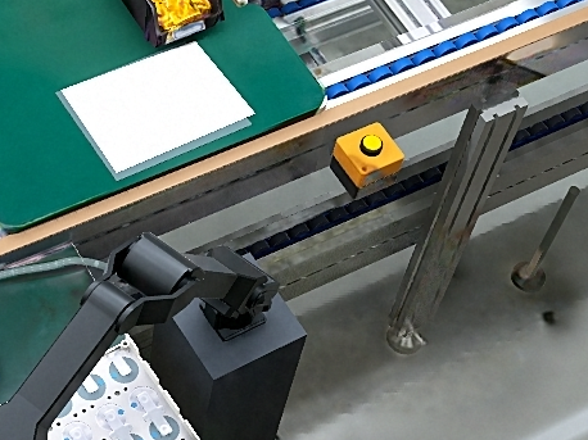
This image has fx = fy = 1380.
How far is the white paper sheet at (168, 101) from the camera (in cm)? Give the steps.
Physical span ≈ 21.7 cm
Endpoints: (85, 137), (225, 78)
Span in the image = √((225 - 85)² + (137 - 78)²) = 152 px
Depth = focal length · physical span / span in the image = 1380 · 21.7 / 152 = 197.0 cm
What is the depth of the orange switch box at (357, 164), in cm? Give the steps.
Physical span ≈ 9.6 cm
Endpoints: (335, 174), (397, 147)
Span in the image = √((397 - 335)² + (174 - 147)²) = 68 px
Depth = focal length · physical span / span in the image = 1380 · 9.6 / 68 = 194.8 cm
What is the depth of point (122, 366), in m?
1.544
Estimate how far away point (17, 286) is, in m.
1.755
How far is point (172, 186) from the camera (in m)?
1.818
